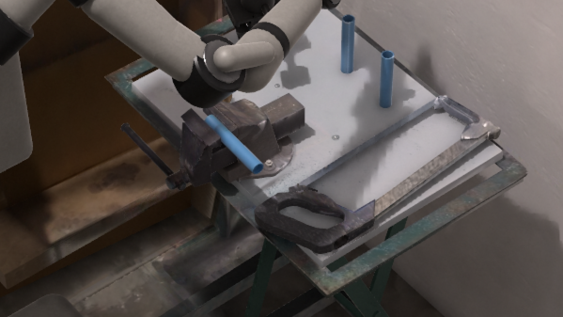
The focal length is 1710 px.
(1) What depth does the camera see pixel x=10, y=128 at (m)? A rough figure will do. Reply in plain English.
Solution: Depth: 2.5 m.
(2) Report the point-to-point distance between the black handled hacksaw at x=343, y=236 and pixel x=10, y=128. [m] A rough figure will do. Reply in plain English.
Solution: I'd say 0.5 m.
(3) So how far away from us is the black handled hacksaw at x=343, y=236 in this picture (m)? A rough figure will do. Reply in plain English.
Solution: Maybe 2.6 m.
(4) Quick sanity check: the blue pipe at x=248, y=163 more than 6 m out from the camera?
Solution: no
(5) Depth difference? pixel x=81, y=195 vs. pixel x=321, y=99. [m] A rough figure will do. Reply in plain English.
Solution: 0.6 m, approximately.
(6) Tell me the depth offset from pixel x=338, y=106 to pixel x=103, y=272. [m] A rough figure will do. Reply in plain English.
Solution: 0.8 m behind.
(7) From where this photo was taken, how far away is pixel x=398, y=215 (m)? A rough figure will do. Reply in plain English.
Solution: Estimated at 2.7 m.
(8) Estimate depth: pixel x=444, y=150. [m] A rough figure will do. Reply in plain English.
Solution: Its depth is about 2.8 m.
